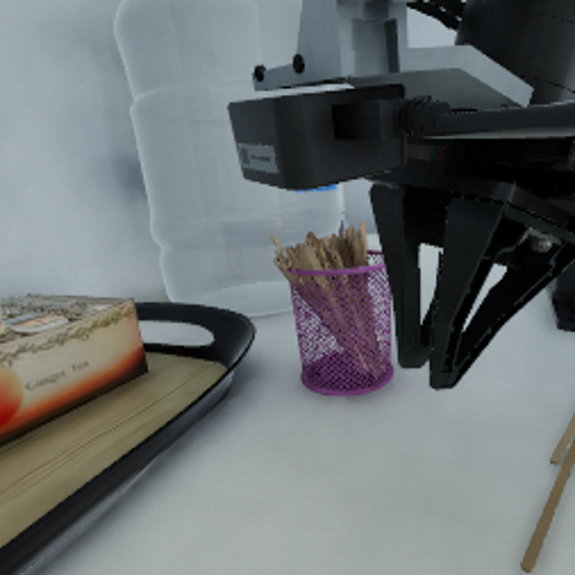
Along the camera's viewing axis, the purple mesh cup at (332,387) is 31.0 cm out.
Along the camera's viewing axis, the point at (378,446) is 24.2 cm out.
Along the camera's viewing axis, the point at (501,476) is 20.0 cm out.
Along the camera's viewing axis, the point at (489,569) is 15.1 cm out.
Along the camera's viewing axis, the point at (514,301) is 15.5 cm out.
Along the camera's viewing axis, the point at (307,28) is 10.0 cm out.
The point at (412,92) appears at a camera distance of 13.6 cm.
The 3D distance between the point at (514,301) and the purple mesh cup at (332,387) comes to 17.9 cm.
